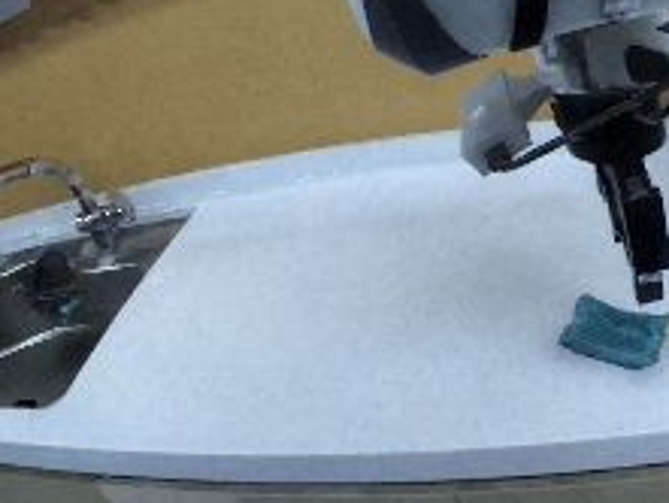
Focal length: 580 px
> camera distance: the teal sponge at [625, 331] less than pixel [95, 374]? Return a boolean.
true
> At what distance from the camera does pixel [183, 401] appear, in m?
approximately 0.626 meters
> Is pixel [582, 13] in front of pixel [455, 301], as seen from the camera? Return a boolean.
true
> Compute the depth of pixel [655, 240] in camera coordinates. Measure in m.
approximately 0.330 meters
> Can you estimate how far the teal sponge at [625, 331] is from pixel [140, 137], in m?
approximately 0.946 meters
> For the log: distance between pixel [95, 374] and pixel [582, 13], in m?
approximately 0.701 meters
> Find the depth of pixel [528, 201]. Measure in m.
approximately 0.792 meters
> Tell me how far it is between pixel [528, 201] and pixel [183, 401]. Measure in m.
approximately 0.532 meters
